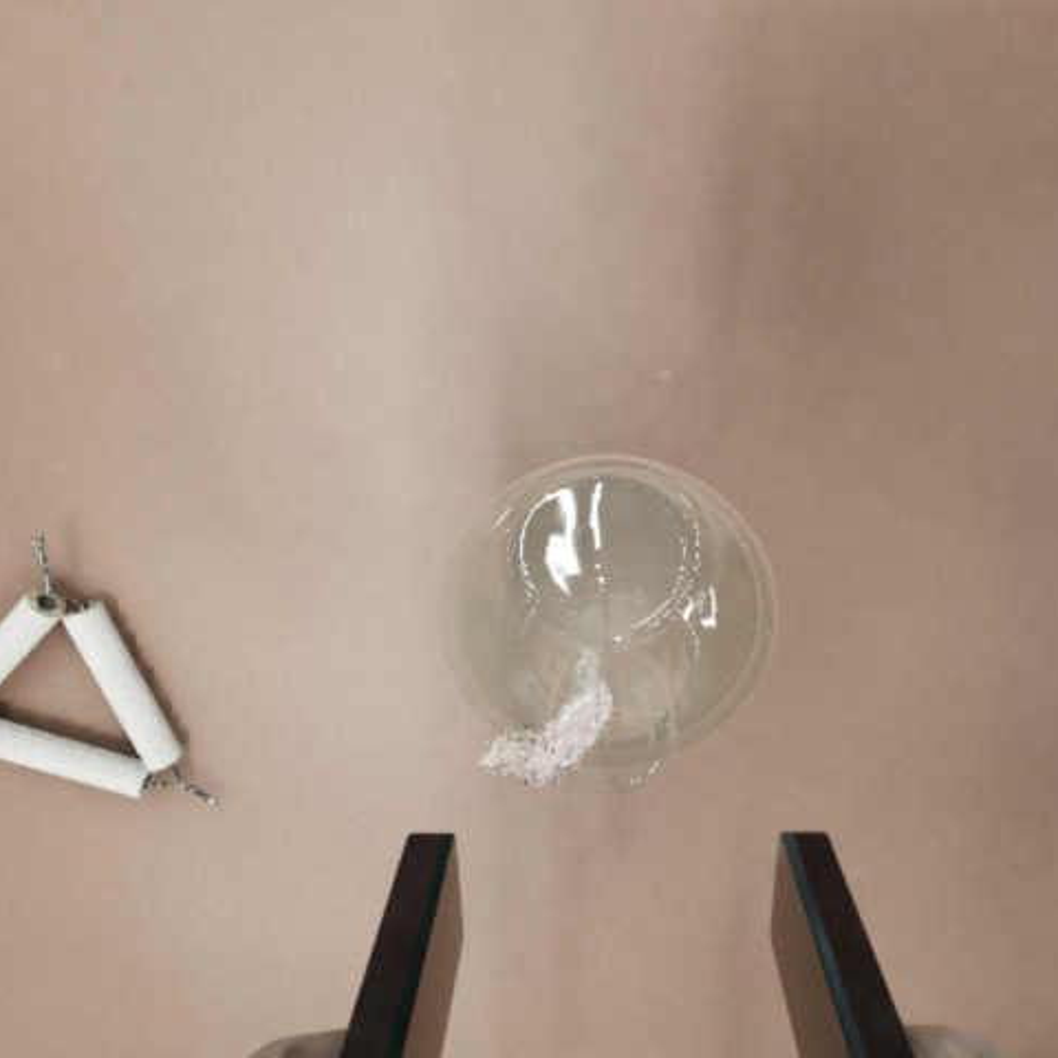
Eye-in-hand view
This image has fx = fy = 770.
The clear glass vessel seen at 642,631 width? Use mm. 76 mm
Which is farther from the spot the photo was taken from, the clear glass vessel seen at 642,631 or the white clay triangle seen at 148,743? the white clay triangle
